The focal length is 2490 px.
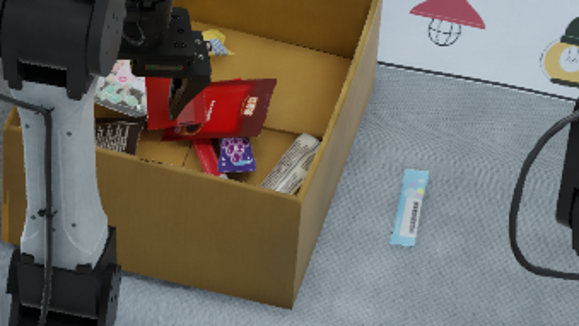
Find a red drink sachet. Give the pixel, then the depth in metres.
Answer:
[233,110], 2.289 metres

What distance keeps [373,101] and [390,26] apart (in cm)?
9.3

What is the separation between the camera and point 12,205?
2.193 meters

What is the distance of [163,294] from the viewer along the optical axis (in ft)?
7.216

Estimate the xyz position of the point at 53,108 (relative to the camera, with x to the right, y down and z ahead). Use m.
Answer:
(-0.180, -0.042, 1.894)

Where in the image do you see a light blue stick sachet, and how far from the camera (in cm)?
[407,197], 229.8 cm

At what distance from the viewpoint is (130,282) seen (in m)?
2.209

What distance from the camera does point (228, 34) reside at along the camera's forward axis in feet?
7.923

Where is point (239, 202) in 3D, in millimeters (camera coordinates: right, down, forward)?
(-43, 34, 2137)

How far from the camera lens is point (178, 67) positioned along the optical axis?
2.180m

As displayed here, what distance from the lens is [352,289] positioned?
87.05 inches

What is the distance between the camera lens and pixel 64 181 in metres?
1.945

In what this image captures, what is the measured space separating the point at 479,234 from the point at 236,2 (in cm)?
33.9

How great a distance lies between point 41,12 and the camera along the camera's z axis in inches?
72.71
